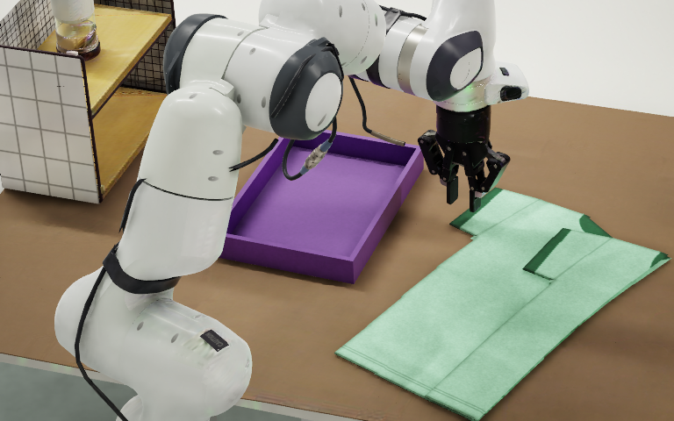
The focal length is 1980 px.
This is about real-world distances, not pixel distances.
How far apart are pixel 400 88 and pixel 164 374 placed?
1.921 ft

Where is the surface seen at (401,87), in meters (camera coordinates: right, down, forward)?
(0.084, -0.160, 2.577)

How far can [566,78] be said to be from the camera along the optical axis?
10.294ft

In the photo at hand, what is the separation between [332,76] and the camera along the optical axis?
7.233ft

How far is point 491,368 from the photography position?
2539 mm

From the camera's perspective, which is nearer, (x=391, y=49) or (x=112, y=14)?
(x=391, y=49)

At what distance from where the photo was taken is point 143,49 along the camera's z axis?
9.689 ft

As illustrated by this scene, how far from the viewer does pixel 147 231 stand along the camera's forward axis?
218.8cm

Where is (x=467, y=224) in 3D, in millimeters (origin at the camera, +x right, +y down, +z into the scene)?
(184, 20, 2809)

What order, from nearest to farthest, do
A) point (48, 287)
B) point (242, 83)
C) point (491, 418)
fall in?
point (242, 83)
point (491, 418)
point (48, 287)

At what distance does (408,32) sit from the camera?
2.559 meters

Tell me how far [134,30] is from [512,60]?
0.620 meters

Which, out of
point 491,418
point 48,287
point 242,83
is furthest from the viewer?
point 48,287

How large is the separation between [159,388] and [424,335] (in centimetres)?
51.1

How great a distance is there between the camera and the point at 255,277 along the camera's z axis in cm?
273.4

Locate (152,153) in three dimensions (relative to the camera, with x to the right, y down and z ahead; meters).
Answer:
(-0.203, -0.062, 2.180)

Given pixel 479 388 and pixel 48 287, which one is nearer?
pixel 479 388

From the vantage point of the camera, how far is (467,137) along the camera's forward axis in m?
2.695

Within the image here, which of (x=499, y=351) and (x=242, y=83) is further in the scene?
(x=499, y=351)

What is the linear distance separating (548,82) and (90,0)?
73.9 centimetres

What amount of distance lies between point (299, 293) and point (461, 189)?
33.3cm

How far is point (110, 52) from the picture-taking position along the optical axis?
115.99 inches

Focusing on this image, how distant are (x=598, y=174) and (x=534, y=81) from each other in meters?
0.282
